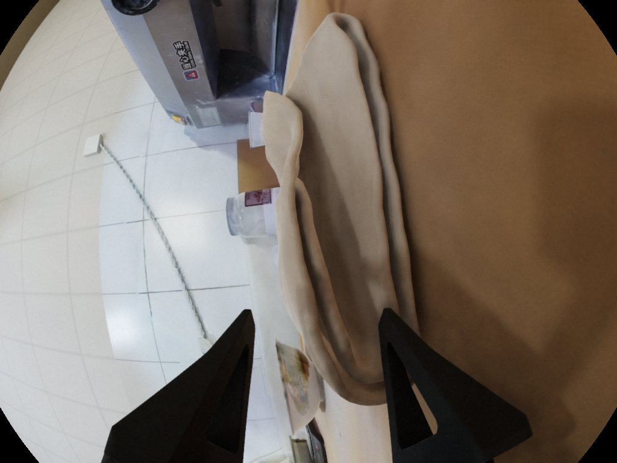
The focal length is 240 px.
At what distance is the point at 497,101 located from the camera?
0.055m

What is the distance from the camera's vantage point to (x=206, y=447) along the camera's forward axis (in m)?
0.044

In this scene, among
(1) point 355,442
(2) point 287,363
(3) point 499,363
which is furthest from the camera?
(2) point 287,363

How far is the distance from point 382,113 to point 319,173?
100 mm

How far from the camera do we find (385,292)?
0.112 m

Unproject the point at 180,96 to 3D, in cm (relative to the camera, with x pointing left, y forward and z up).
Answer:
(35.2, 53.8, 37.0)

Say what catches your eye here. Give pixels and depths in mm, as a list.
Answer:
- large folded sheet [343,265]: 161 mm
- metal machine [284,30]: 401 mm
- twisted white cord [162,237]: 721 mm

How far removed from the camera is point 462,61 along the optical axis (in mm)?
63

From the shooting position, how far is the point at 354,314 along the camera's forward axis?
152 mm

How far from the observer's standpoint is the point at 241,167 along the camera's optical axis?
794mm

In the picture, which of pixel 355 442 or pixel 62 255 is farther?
pixel 62 255

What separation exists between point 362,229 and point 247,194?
584 mm

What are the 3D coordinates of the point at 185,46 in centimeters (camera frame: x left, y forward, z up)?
(26.4, 37.1, 39.7)

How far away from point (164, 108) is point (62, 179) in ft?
2.097

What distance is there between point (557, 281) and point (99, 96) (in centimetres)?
144.5

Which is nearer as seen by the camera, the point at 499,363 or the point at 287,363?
the point at 499,363

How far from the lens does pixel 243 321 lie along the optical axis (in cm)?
8.9

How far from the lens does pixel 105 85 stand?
2.466ft
